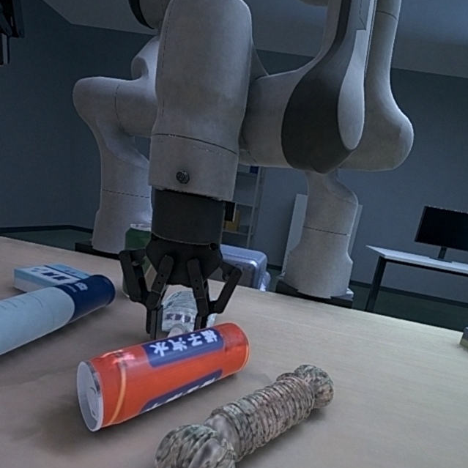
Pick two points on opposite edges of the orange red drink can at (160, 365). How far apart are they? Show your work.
True size ≈ 5.0 cm
Edges: (152, 341), (172, 399)
Size in the image = √((172 − 152)² + (399 − 341)²) = 61 px
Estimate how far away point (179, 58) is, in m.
0.23
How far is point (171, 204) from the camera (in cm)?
26.2
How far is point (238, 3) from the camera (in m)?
0.24
